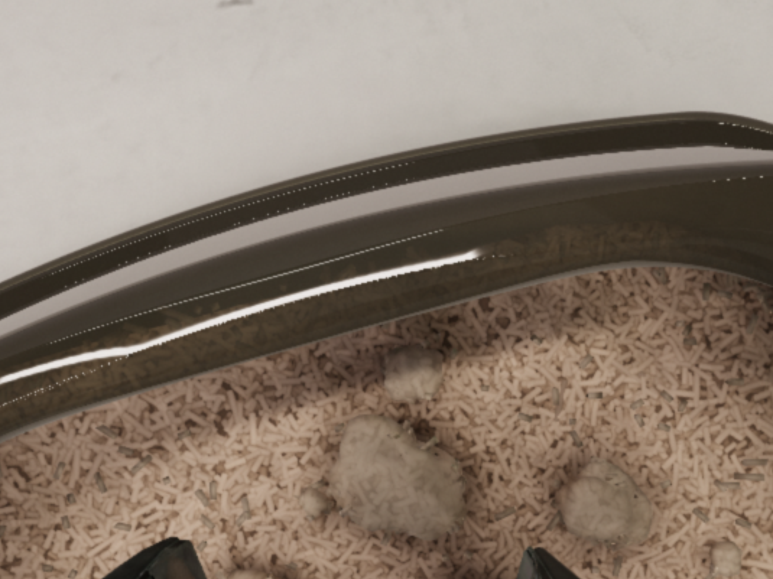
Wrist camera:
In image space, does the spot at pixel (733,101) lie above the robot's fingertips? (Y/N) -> Y
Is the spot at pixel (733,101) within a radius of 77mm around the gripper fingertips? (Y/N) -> N
